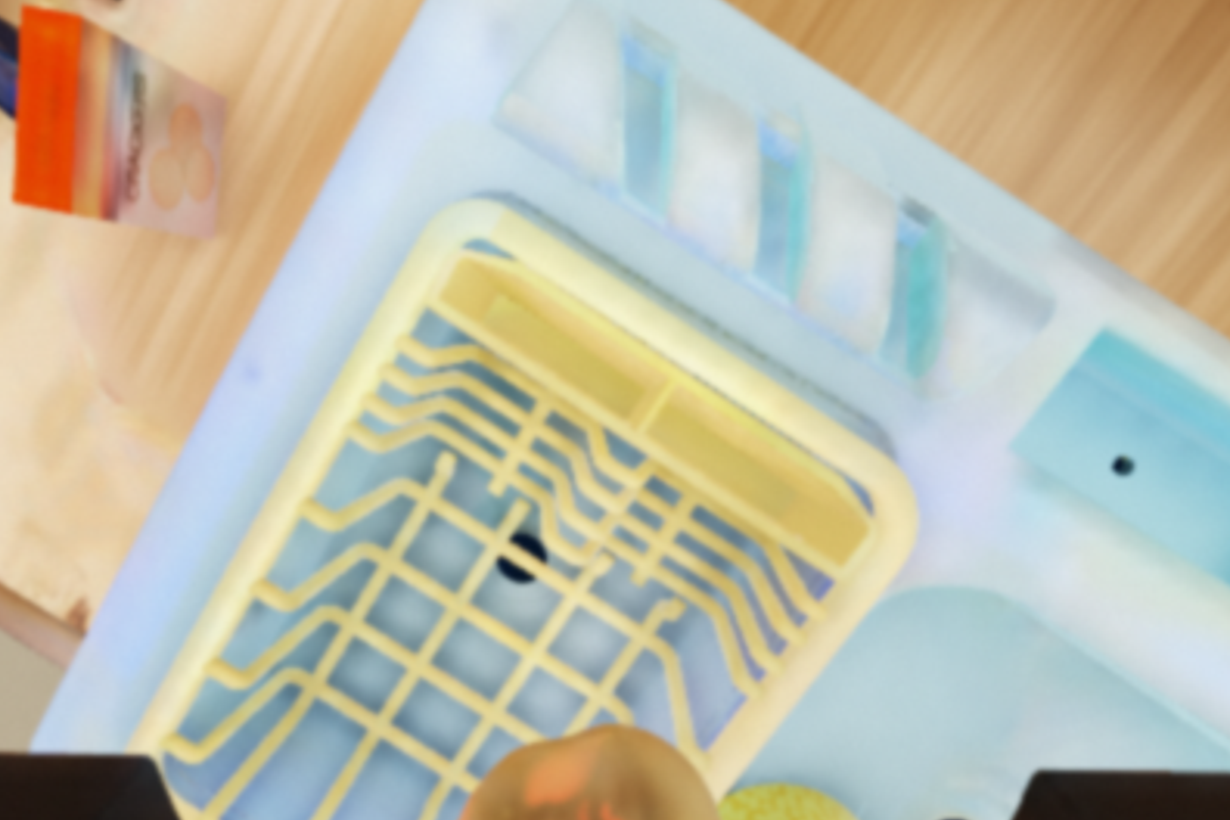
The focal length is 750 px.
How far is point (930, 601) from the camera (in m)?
0.230
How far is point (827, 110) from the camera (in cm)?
15.4
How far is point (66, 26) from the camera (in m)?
0.177
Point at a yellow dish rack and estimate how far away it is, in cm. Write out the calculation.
Pixel: (479, 287)
Edge pixels: (276, 483), (735, 781)
Apparent size = √((735 - 276)² + (781 - 483)²) = 547 px
Physical size ≈ 12.8 cm
Distance = focal length · physical size / apparent size = 750 · 12.8 / 547 = 17.6 cm
